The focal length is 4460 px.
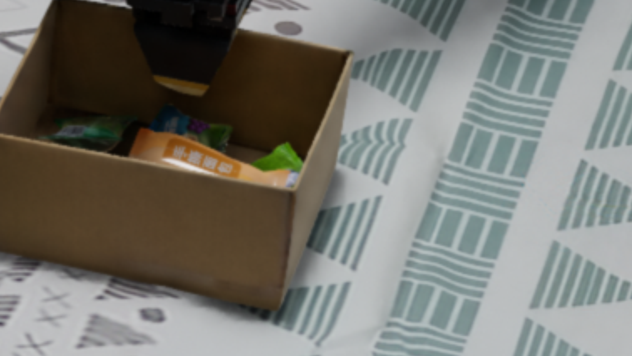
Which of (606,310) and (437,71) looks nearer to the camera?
(606,310)

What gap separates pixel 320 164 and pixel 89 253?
149mm

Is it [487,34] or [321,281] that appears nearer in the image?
[321,281]

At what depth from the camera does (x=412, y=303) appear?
268.2 centimetres

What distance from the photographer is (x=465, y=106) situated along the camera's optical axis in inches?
111.54

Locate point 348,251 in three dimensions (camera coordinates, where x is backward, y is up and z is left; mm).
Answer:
(-2719, -45, -20)

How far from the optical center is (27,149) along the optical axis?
2644 millimetres

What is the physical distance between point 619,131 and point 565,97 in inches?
1.78

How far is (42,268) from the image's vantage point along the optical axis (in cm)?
268.2

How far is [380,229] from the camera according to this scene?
8.960ft

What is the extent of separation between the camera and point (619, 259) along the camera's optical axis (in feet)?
8.964

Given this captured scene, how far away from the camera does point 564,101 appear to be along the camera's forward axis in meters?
2.846

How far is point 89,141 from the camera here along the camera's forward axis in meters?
2.748

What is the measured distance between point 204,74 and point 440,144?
0.173 metres

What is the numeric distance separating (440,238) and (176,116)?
0.181 meters

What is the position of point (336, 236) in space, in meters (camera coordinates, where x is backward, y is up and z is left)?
(-2.731, -0.036, -0.013)

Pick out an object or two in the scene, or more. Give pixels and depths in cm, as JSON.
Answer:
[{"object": "green snack packet", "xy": [77, 127], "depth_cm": 275.3}]
